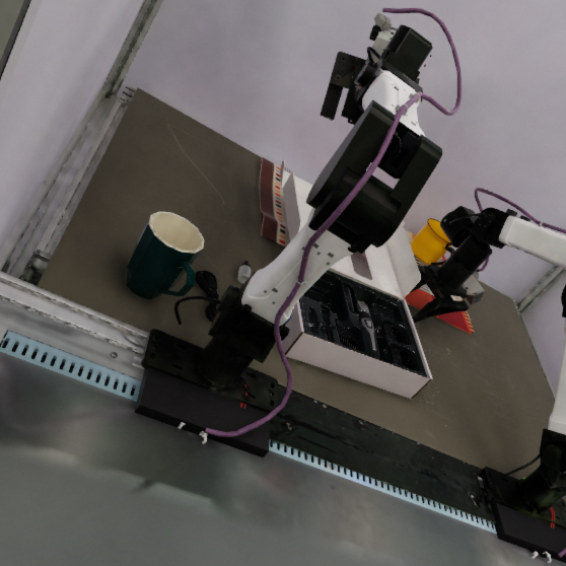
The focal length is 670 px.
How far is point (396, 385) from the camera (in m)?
1.181
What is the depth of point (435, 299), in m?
1.341
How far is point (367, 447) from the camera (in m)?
1.042
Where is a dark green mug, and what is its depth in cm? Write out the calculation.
Position in the image: (161, 248)
Endpoints: (154, 299), (175, 214)
Size in the image = sqrt((175 - 154)**2 + (299 - 214)**2) = 88 px
True size ~ 12.8 cm
Distance = focal length * true size / size in the image = 670 * 12.8 / 88 = 97.5 cm
